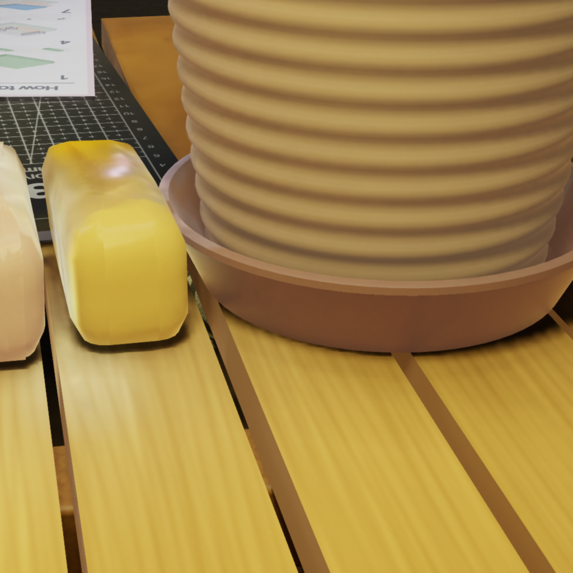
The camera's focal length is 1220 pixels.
Point (529, 477) is how far from the camera, in centimetres? Tell me briefly.
Estimated at 26.8 centimeters.

Point (540, 184) is how far from the camera, in centimetres? Tell me briefly.
Estimated at 31.4 centimeters.

Point (219, 38) is how far from the camera, in centimetres? Tell me briefly.
Estimated at 29.4 centimeters.

Point (400, 463) is how far from the camera, in centimetres? Tell me briefly.
Estimated at 27.2 centimeters.

Point (494, 527) is how far from the camera, in centimetres? Tell me briefly.
Estimated at 25.2 centimeters.

